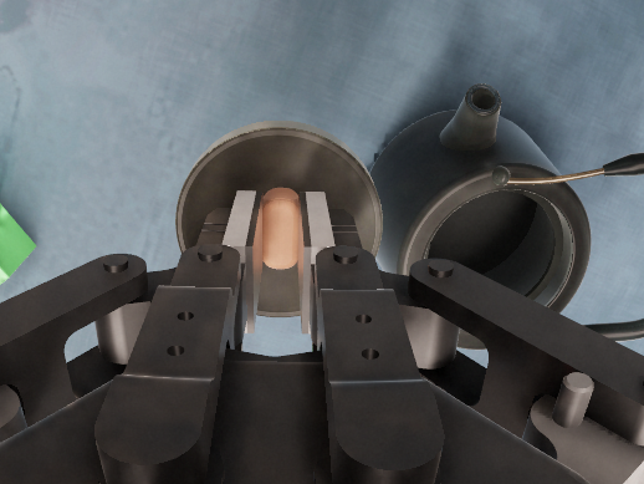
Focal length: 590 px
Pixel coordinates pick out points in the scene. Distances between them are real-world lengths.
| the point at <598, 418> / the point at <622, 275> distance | 0.253 m |
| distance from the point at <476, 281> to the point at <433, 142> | 0.131 m |
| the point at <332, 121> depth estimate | 0.258 m |
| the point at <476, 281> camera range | 0.110 m |
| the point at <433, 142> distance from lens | 0.230 m |
